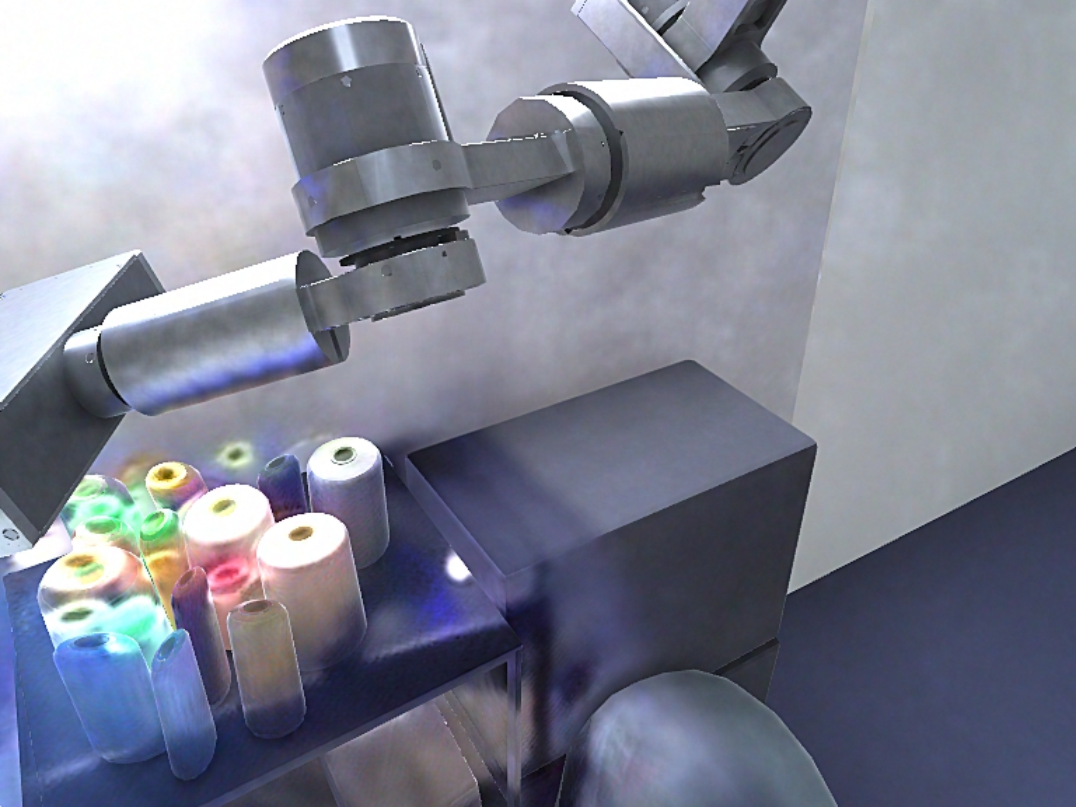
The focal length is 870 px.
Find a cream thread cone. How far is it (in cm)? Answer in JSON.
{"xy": [311, 586], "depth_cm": 58.3}
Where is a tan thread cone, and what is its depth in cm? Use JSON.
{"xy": [265, 639], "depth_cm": 53.7}
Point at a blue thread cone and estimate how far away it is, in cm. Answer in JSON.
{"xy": [93, 660], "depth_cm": 50.8}
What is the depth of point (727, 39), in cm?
51.8
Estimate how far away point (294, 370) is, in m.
0.34
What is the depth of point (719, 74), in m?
0.52
